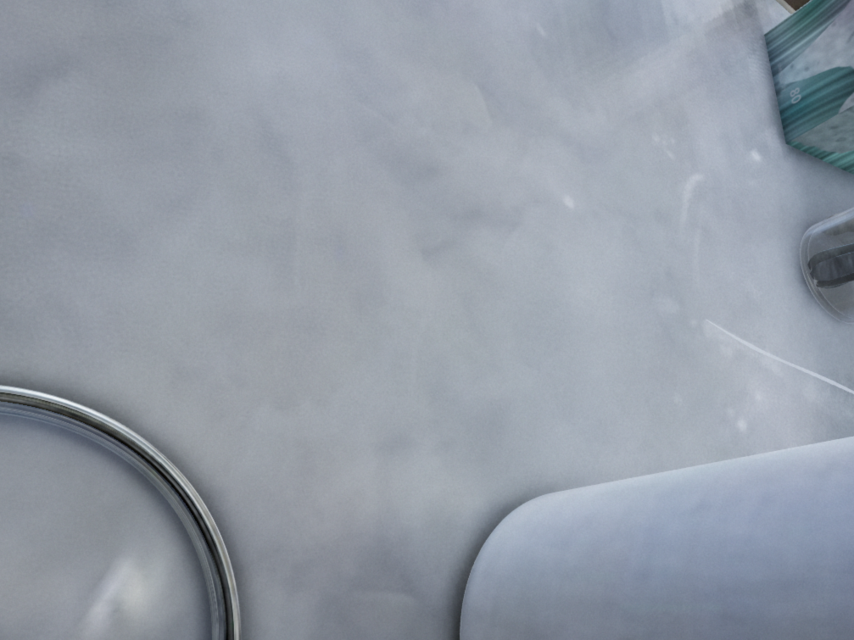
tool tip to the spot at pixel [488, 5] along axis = 0.37 meters
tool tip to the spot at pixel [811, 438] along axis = 0.29 meters
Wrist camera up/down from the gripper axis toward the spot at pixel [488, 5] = Up
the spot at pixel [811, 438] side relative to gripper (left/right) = Right
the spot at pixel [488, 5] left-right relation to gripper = Right
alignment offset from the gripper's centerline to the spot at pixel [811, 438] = Right: 0.22 meters, then down: 0.14 meters
